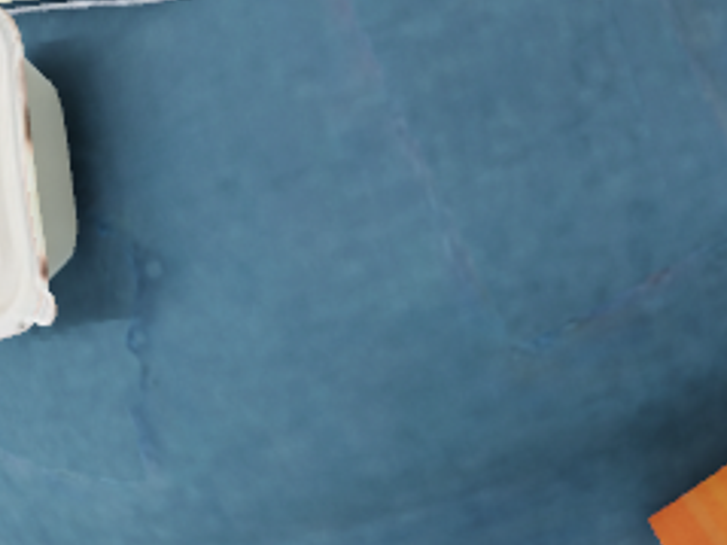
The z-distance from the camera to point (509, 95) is 190 millimeters.
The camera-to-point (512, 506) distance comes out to 220 millimeters.
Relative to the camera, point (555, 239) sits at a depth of 197 millimeters.
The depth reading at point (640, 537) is 214 millimeters.
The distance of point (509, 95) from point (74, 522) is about 309 millimeters.
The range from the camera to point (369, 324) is 214 millimeters.
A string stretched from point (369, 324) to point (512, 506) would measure 102 millimeters.
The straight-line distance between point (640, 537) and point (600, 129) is 186 millimeters.
